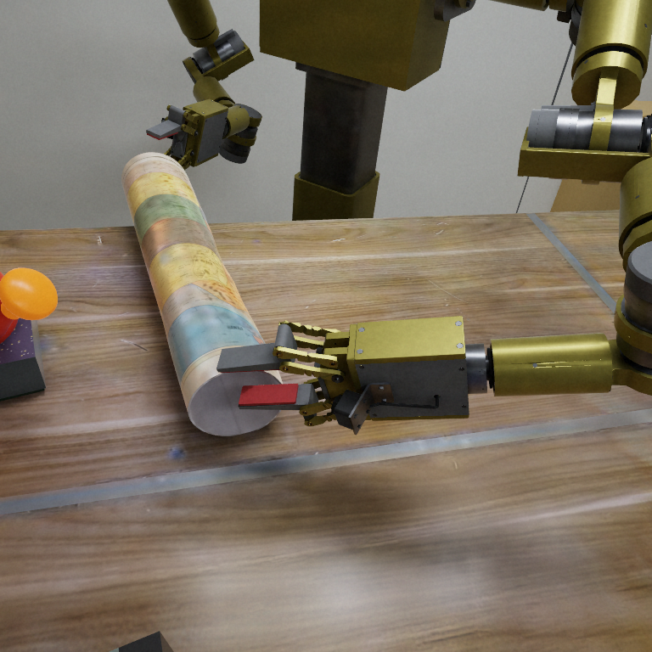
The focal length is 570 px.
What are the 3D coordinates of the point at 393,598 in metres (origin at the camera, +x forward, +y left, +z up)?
(0.483, -0.057, -0.231)

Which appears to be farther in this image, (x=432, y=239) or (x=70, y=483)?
(x=432, y=239)

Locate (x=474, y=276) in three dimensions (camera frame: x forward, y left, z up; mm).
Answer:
(858, -224, 75)

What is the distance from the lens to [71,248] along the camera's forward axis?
82.5 cm

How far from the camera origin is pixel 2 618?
0.45 m

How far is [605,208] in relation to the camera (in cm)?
196.3

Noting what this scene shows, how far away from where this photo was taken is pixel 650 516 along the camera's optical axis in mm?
566

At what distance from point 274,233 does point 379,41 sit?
361 mm

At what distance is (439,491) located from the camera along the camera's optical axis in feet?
1.86

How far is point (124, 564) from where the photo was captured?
0.49 meters

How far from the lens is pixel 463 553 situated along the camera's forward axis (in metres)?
0.52

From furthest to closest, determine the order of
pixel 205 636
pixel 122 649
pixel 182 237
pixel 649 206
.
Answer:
pixel 182 237
pixel 649 206
pixel 205 636
pixel 122 649

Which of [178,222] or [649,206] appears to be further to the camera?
[178,222]

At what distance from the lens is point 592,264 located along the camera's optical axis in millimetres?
912

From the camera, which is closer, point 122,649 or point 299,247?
point 122,649

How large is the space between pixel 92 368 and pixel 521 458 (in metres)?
0.48

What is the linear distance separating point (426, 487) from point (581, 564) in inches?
5.98

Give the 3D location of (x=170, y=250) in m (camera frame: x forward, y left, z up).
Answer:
(0.680, 0.185, 0.090)

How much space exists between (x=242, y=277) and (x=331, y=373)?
367mm

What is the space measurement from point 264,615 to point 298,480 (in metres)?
0.13

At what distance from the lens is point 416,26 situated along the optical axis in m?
0.89

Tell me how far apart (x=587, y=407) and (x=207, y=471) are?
1.447ft

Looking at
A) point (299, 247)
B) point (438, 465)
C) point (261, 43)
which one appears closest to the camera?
point (438, 465)
